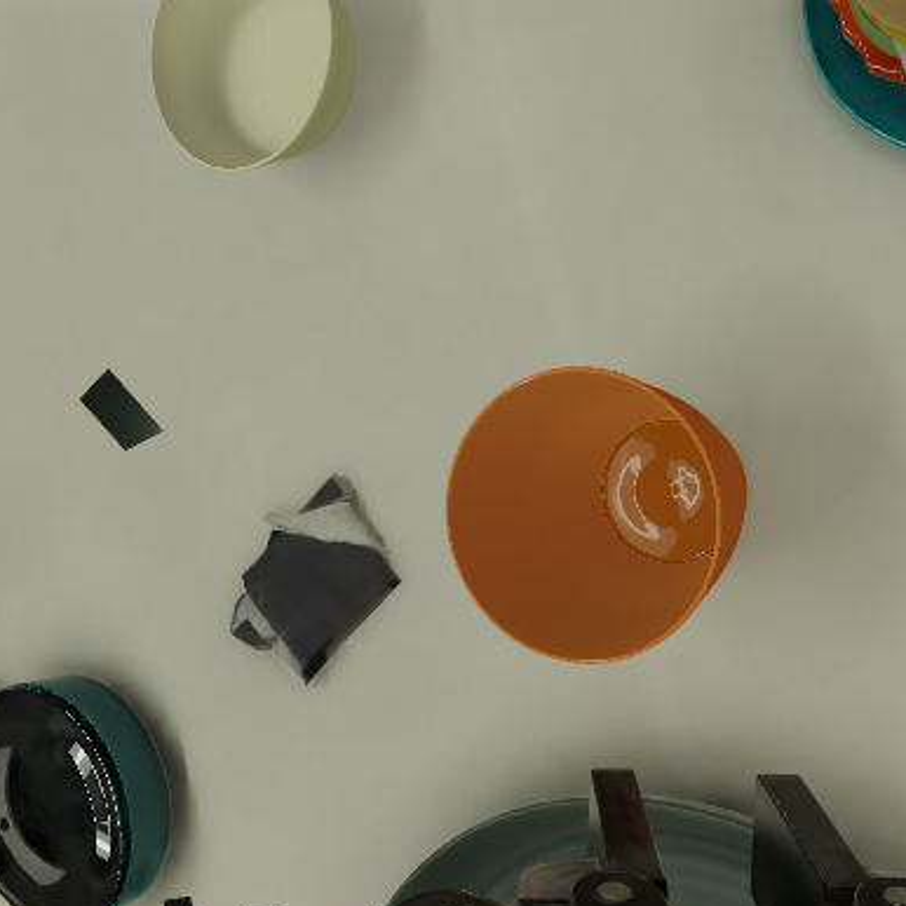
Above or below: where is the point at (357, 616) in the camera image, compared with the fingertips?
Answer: above
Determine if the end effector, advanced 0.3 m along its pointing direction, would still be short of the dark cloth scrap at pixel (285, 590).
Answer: no
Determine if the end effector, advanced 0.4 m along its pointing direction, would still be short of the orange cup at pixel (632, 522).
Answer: no
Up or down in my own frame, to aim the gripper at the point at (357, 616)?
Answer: down
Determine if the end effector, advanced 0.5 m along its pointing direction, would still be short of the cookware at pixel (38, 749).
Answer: no
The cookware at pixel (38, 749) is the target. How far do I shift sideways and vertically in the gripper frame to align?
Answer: 0.237 m left, then 0.092 m down
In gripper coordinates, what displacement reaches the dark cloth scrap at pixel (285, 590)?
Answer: 0.122 m left, then 0.015 m down, then 0.241 m forward
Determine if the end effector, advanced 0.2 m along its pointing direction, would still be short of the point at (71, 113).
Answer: yes
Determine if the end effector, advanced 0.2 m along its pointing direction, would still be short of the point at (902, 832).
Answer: no
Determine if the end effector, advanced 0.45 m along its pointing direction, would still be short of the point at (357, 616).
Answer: no
